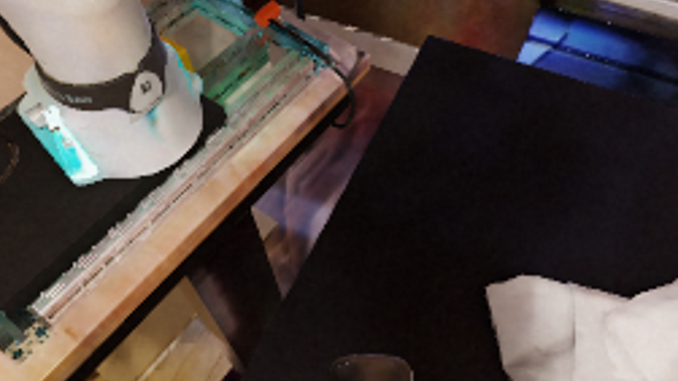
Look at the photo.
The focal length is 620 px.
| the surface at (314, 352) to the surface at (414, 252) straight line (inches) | 5.9 |
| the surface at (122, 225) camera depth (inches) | 28.0 |
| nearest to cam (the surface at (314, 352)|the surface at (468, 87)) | surface at (314, 352) |
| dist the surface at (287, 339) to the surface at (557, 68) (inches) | 33.6 |
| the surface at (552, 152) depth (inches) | 29.7 |
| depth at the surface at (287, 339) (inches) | 25.9 |
